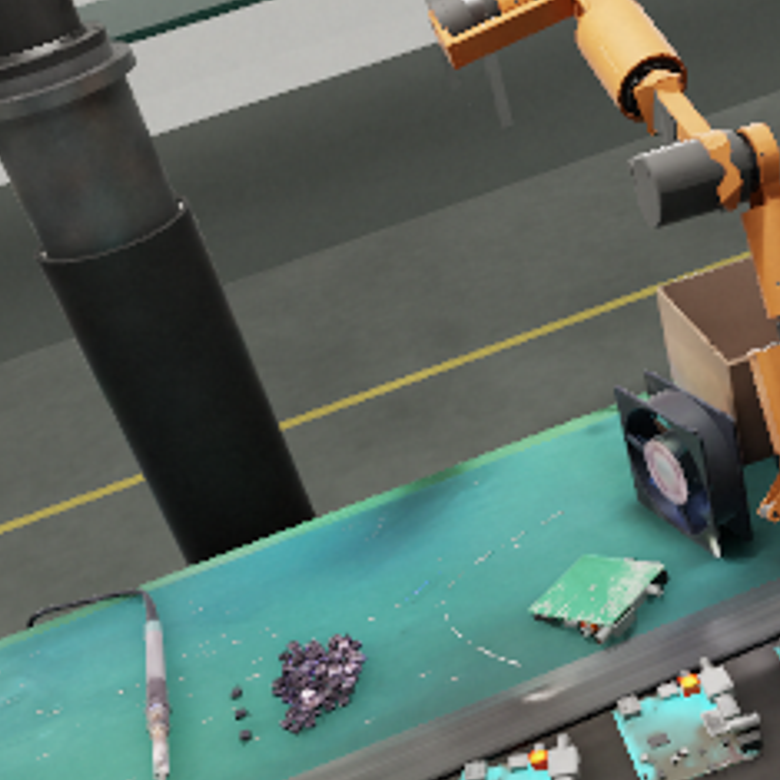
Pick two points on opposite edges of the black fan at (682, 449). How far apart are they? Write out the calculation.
Physical size ~ 15.1 cm
Endpoints: (669, 382), (702, 547)
Size in pixels = sqrt((702 - 669)**2 + (547 - 382)**2) = 168 px
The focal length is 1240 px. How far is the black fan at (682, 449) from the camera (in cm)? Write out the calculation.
Distance = focal length * physical size / size in pixels = 1240 * 15.1 / 168 = 111.5 cm
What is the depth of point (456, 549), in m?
1.207
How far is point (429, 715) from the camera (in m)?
1.025
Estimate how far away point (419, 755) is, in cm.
98.9
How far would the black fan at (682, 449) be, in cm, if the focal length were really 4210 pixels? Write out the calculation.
Distance = focal length * physical size / size in pixels = 4210 * 15.1 / 168 = 378.4 cm
